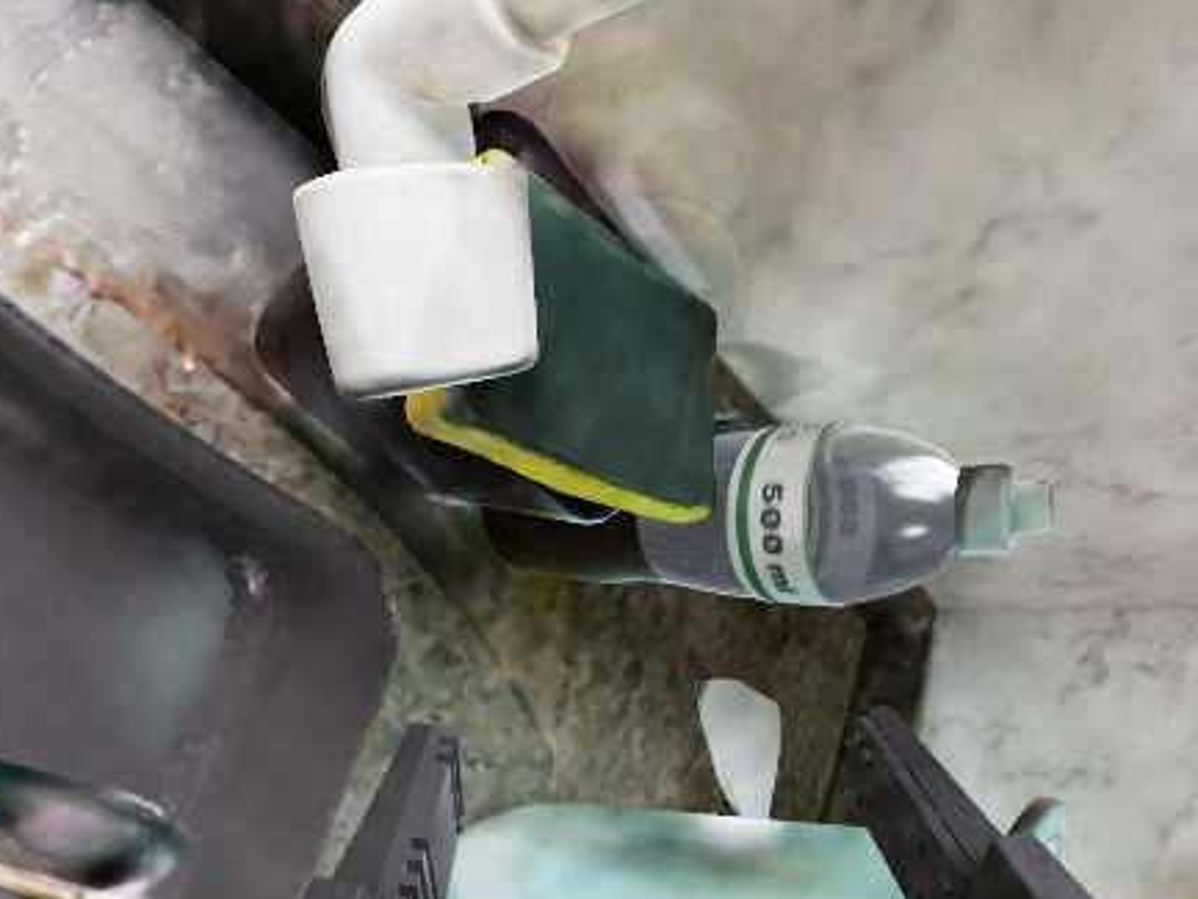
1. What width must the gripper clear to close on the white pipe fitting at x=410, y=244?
0.040 metres
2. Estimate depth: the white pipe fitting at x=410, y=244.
0.114 metres
